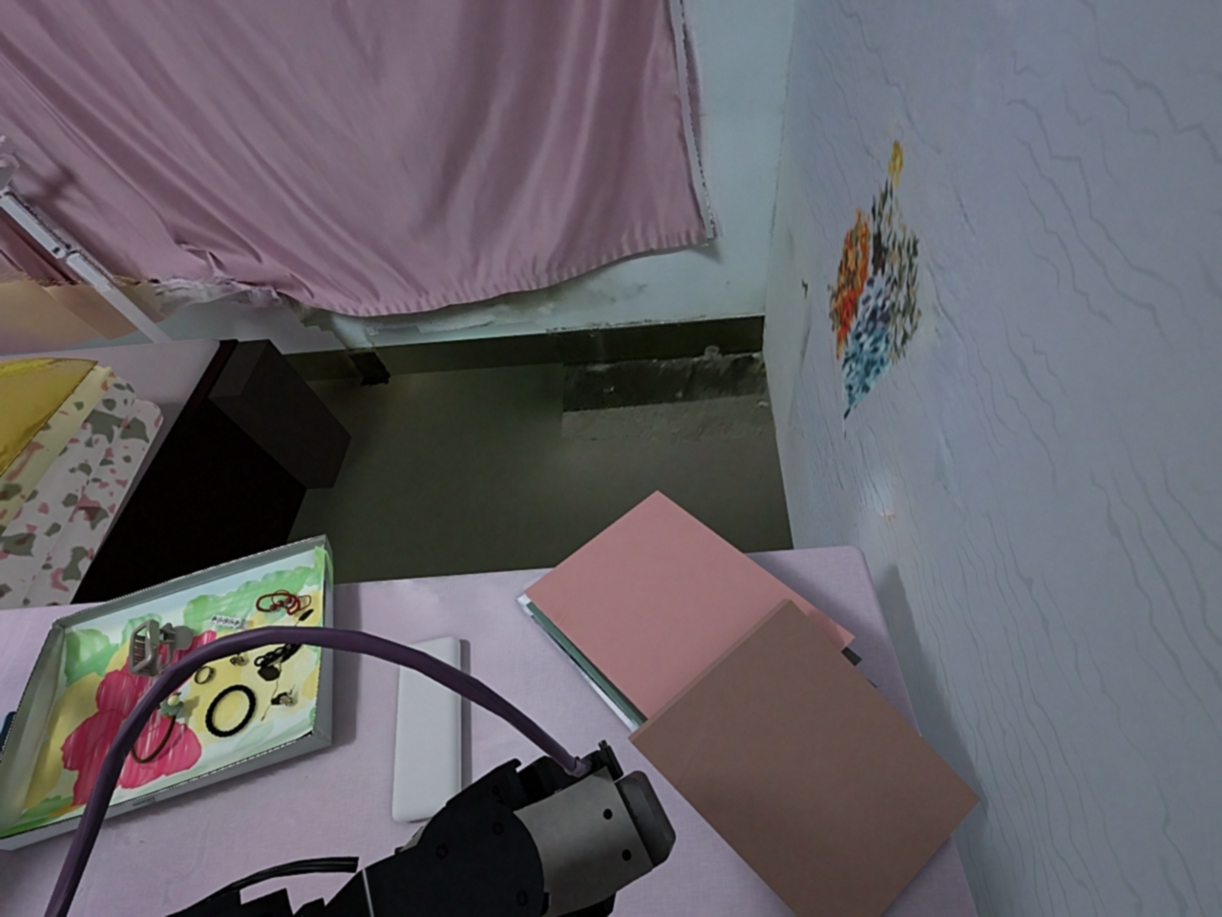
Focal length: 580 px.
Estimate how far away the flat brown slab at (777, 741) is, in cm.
50.2
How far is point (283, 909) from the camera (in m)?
0.242
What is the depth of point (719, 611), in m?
0.573
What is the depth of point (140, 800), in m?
0.602
